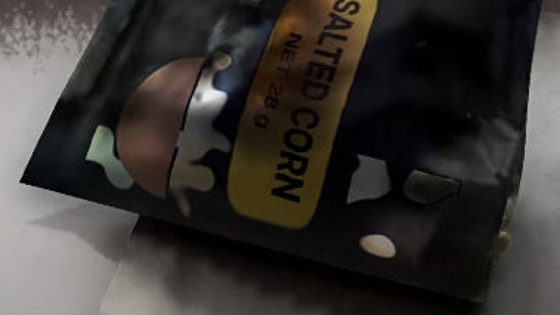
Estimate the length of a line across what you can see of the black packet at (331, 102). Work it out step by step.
True span ≈ 16.1 cm
Edges: (90, 39), (524, 153)
Span in the image = √((524 - 90)² + (153 - 39)²) = 449 px
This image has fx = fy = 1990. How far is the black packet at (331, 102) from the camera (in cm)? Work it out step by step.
Distance from the camera = focal length × true span / span in the image = 1990 × 16.1 / 449 = 71.4 cm
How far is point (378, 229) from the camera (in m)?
0.660
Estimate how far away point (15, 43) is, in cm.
79.2
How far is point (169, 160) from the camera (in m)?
0.684
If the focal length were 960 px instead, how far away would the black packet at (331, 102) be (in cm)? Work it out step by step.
Distance from the camera = focal length × true span / span in the image = 960 × 16.1 / 449 = 34.4 cm
